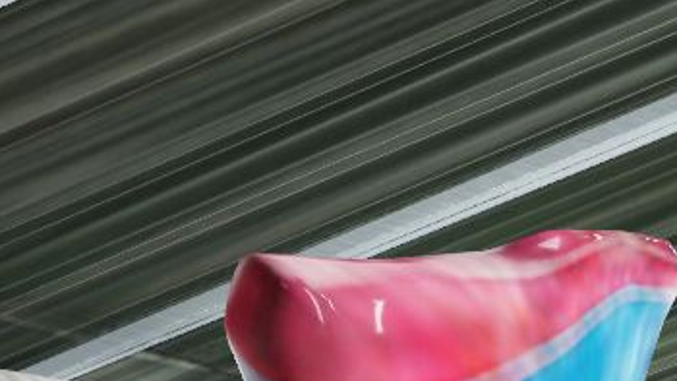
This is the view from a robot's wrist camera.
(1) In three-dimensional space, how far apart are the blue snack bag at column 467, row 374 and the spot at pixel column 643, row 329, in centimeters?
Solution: 8.3 centimeters.
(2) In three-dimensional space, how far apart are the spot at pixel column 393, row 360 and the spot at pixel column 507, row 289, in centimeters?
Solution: 3.6 centimeters.
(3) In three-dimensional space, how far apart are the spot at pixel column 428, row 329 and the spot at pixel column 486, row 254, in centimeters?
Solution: 2.8 centimeters.
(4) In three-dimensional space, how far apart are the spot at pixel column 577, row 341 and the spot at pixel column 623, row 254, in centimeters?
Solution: 2.6 centimeters.
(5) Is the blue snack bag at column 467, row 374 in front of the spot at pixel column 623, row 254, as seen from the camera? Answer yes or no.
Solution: Yes.
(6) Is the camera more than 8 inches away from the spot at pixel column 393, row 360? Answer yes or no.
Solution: No.
